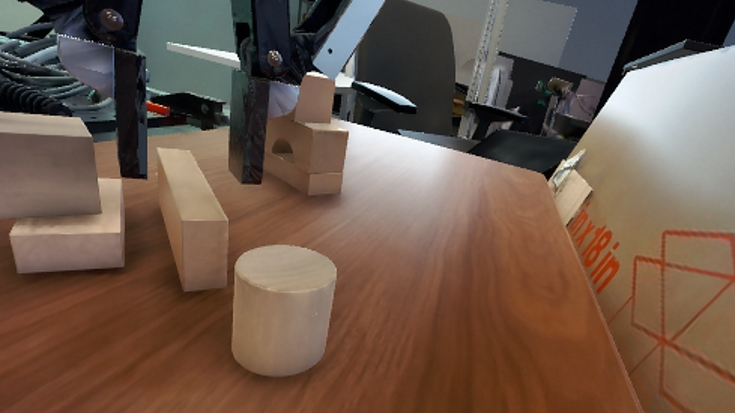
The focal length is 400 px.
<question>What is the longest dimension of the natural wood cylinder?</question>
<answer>~1.6 in</answer>
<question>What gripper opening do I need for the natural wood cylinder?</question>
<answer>~1.1 in</answer>
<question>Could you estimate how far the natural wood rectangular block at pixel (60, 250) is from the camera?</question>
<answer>~5.3 in</answer>
